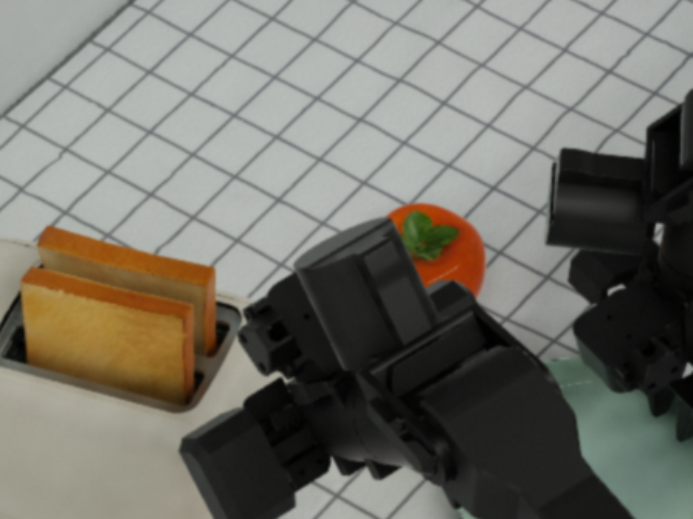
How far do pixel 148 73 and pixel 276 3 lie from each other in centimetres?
11.5

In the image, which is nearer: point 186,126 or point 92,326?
point 92,326

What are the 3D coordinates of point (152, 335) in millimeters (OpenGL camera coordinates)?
(-119, -47, -2279)

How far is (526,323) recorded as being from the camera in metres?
2.526

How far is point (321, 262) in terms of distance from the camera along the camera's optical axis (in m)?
1.908

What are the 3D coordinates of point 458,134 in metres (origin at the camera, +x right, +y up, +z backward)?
(0.079, 0.089, -2.651)

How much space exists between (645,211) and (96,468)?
376 millimetres

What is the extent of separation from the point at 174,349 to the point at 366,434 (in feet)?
1.162

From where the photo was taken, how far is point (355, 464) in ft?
6.601

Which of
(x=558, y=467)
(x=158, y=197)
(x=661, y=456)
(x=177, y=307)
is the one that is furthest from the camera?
(x=158, y=197)

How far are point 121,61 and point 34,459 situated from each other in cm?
47.1

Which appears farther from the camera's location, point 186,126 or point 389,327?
point 186,126

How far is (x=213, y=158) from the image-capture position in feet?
8.683

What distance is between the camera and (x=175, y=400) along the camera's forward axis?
2.305 m

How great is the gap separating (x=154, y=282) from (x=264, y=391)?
286 millimetres

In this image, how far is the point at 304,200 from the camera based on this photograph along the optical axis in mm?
2614

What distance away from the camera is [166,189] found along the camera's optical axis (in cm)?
262.9

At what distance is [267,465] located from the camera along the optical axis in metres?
1.995

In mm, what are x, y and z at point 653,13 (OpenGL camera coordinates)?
(224, 180, -2721)

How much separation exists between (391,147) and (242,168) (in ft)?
0.350

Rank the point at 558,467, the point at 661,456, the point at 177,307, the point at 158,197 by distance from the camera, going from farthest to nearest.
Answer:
the point at 158,197 > the point at 661,456 > the point at 177,307 > the point at 558,467

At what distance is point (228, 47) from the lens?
2722 millimetres
